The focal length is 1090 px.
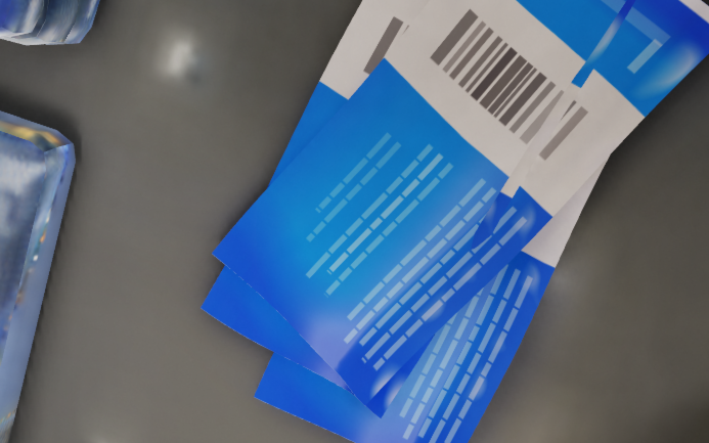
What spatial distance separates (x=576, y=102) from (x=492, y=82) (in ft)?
0.07

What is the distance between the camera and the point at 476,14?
25.9 cm

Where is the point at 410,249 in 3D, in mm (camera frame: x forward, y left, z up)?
(272, -14, -7)

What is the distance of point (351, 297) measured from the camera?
27.8 cm

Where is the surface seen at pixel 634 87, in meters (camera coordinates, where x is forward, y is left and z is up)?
(0.253, -0.065, 0.031)

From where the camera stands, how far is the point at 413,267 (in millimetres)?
273

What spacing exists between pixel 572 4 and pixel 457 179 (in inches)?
1.93

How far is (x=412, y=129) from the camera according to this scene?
0.27 metres

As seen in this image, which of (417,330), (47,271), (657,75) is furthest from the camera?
(47,271)

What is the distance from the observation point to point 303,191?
27.6 cm

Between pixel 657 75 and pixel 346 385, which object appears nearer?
pixel 657 75

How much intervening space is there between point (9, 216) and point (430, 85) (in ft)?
0.37

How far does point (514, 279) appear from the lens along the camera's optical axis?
273mm

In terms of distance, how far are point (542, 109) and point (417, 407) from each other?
3.32 inches

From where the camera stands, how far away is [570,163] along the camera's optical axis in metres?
0.26

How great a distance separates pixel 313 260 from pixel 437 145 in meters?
0.04

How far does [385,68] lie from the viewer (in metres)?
0.27

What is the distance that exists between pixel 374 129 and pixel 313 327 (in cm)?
5.4

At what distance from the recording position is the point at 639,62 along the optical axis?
9.96 inches

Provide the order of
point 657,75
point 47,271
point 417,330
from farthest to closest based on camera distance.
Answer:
point 47,271, point 417,330, point 657,75

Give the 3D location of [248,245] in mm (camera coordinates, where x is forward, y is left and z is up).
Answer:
(281, 28, -6)

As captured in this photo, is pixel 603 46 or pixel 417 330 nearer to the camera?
pixel 603 46
